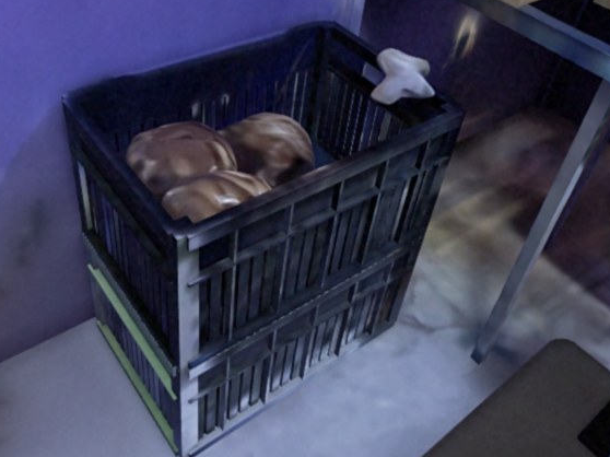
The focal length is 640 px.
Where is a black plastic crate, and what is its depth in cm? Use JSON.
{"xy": [301, 234], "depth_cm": 95.7}
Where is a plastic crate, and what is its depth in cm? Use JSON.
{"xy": [279, 364], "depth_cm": 117.1}
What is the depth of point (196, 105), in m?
1.15
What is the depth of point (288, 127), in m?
1.15
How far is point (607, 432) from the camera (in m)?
1.03
